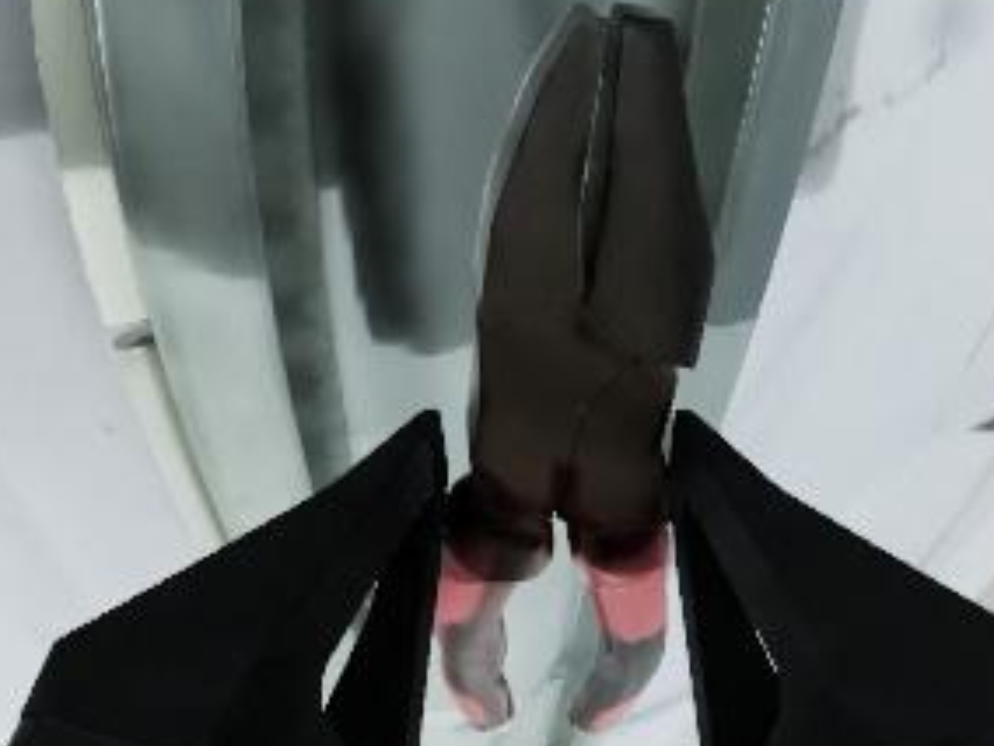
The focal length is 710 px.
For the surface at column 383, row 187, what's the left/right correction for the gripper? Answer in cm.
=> 3.1 centimeters left
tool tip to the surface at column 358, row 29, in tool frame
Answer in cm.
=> 3.1 centimeters left, then 6.4 centimeters up, then 2.4 centimeters forward
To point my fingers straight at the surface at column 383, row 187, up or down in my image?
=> up
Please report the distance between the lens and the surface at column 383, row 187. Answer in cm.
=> around 12.4 centimeters
